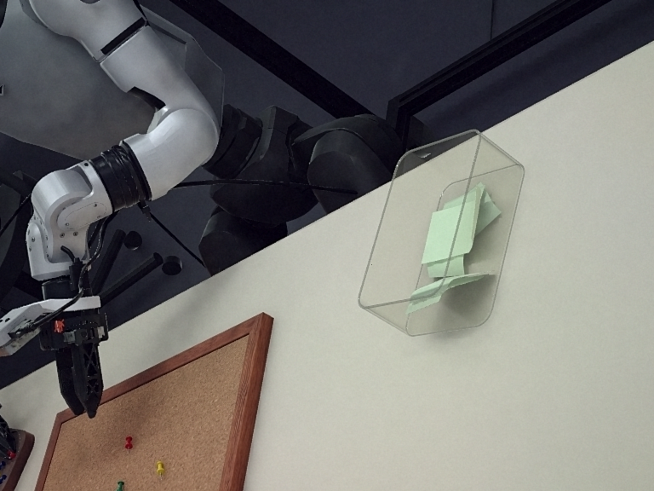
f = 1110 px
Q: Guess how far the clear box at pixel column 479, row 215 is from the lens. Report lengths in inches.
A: Approximately 33.8 in.
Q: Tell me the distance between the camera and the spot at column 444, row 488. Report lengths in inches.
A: Approximately 31.5 in.
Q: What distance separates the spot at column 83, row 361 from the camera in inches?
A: Approximately 44.0 in.
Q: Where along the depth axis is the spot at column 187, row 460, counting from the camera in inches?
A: Approximately 42.1 in.
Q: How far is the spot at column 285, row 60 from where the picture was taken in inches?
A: Approximately 88.6 in.
